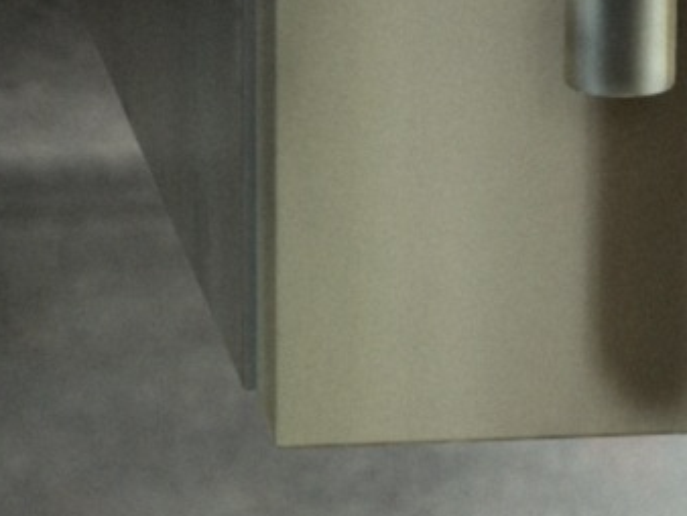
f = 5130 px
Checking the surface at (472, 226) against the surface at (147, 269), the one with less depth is the surface at (472, 226).
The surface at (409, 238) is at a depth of 58.5 centimetres.
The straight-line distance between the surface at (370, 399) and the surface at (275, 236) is 2.2 centimetres.
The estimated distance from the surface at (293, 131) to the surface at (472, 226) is 2.4 centimetres.
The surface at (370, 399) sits 58.9 centimetres from the camera.
